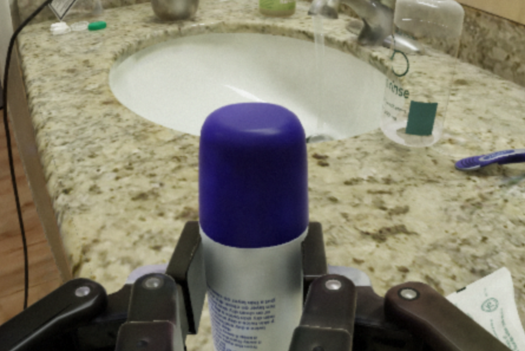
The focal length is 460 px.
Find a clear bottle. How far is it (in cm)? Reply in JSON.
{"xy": [421, 118], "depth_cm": 37.4}
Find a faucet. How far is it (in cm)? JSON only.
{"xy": [380, 15], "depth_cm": 63.3}
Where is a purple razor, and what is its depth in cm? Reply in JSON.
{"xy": [486, 160], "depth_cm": 35.8}
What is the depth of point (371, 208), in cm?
31.7
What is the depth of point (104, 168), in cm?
34.8
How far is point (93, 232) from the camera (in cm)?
28.3
